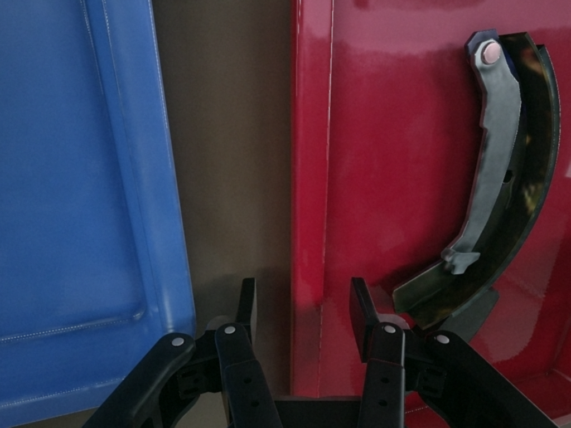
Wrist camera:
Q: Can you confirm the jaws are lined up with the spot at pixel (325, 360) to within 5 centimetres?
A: no
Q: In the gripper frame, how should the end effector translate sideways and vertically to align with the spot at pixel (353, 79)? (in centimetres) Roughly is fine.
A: Move 2 centimetres to the right and 10 centimetres up.
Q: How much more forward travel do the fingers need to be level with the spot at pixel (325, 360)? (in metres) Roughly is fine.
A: Roughly 0.02 metres ahead of the tips.
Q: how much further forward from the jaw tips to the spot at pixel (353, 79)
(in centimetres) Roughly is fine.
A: I'd say 2 centimetres.
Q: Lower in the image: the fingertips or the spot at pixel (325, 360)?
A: The spot at pixel (325, 360) is lower in the image.
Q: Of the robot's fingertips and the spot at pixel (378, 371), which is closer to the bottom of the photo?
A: The spot at pixel (378, 371) is nearer the bottom of the photo than the robot's fingertips.
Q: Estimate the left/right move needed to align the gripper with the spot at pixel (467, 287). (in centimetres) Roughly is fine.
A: I'd say 10 centimetres to the right.
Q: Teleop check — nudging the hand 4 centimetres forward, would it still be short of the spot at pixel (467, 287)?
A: no
